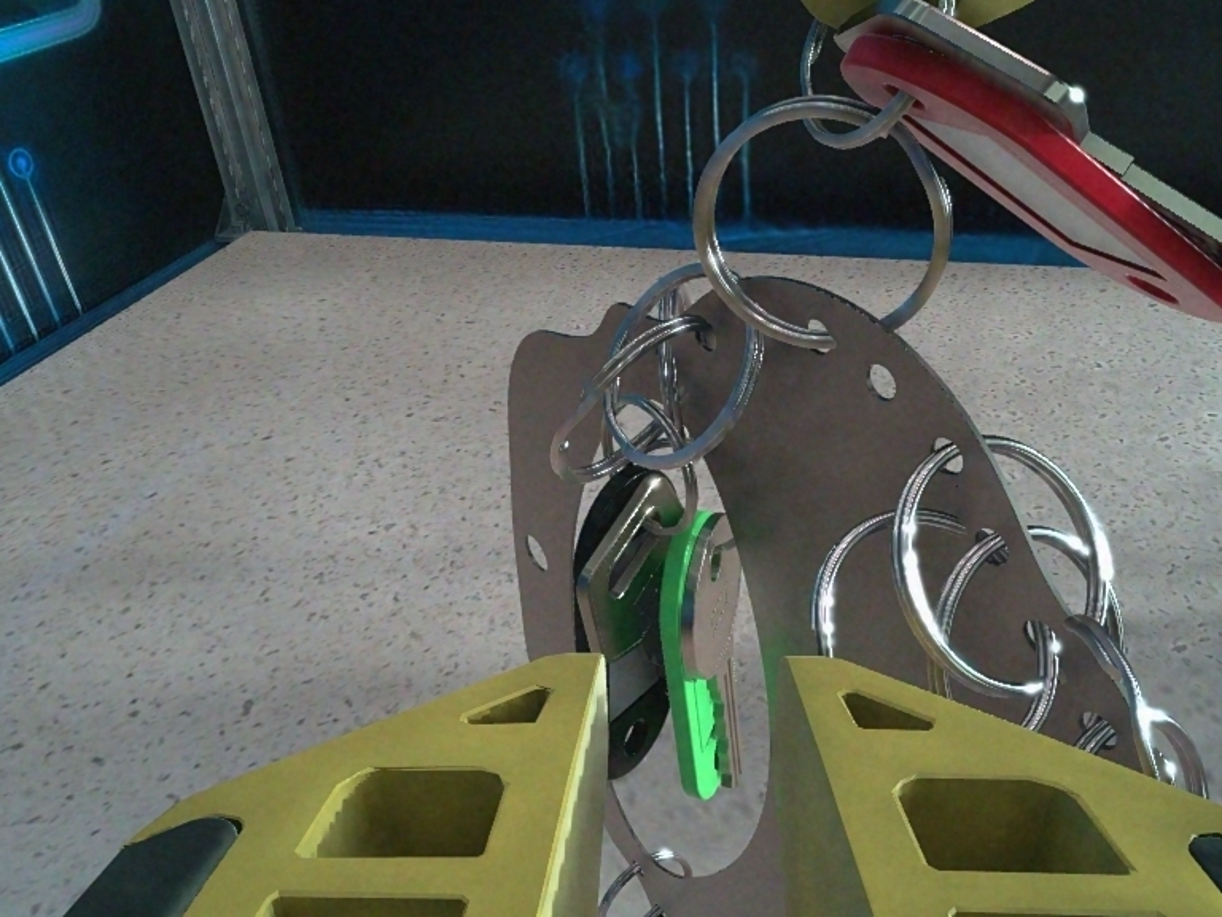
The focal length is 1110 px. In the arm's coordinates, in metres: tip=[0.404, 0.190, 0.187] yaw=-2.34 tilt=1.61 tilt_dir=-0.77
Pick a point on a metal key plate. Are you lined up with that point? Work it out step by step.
Metal key plate: at (820, 511)
Going straight down, the gripper lands: below the image
Gap right in the image ≈ 0.016 m
Gap up in the image ≈ 0.034 m
Image right, in the arm's axes = (cos(yaw), sin(yaw)) = (cos(-2.34), sin(-2.34)) = (-0.696, -0.718)
Image up, in the arm's axes = (-sin(yaw), cos(yaw)) = (0.718, -0.696)
Move = gap right × image right + gap up × image up = 0.016 × (-0.696, -0.718) + 0.034 × (0.718, -0.696) = (0.013, -0.035) m
Goal = tip + move = (0.404, 0.190) + (0.013, -0.035) = (0.417, 0.155) m
Length of the move = √(0.013² + (-0.035)²) = 0.037 m
Lined up (within 0.02 m)? 0.037 ≥ 0.02, so no
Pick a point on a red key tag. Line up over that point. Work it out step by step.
Red key tag: at (988, 120)
Going straight down, the gripper lands: below the image
Gap right in the image ≈ 0.026 m
Gap up in the image ≈ 0.017 m
Image right, in the arm's axes = (cos(yaw), sin(yaw)) = (cos(-2.34), sin(-2.34)) = (-0.696, -0.718)
Image up, in the arm's axes = (-sin(yaw), cos(yaw)) = (0.718, -0.696)
Move = gap right × image right + gap up × image up = 0.026 × (-0.696, -0.718) + 0.017 × (0.718, -0.696) = (-0.006, -0.030) m
Goal = tip + move = (0.404, 0.190) + (-0.006, -0.030) = (0.398, 0.160) m
Length of the move = √((-0.006)² + (-0.030)²) = 0.031 m
Lined up already (within 0.02 m)? 0.031 ≥ 0.02, so no
